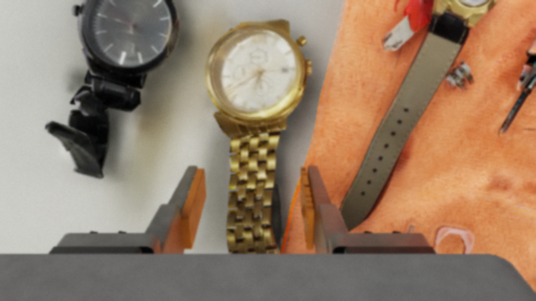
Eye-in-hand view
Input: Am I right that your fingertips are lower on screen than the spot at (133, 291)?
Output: Nope.
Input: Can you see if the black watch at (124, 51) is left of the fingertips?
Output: Yep.
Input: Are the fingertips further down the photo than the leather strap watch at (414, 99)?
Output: Yep.
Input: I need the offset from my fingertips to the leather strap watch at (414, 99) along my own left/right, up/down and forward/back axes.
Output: Right 0.077 m; up 0.027 m; forward 0.034 m.
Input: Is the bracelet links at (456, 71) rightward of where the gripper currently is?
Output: Yep.
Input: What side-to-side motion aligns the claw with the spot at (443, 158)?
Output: Right 0.095 m.
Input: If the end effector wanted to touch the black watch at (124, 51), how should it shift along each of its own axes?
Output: Left 0.059 m; up 0.051 m; forward 0.030 m.
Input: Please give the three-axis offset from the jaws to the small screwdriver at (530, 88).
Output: Right 0.134 m; up 0.032 m; forward 0.037 m.
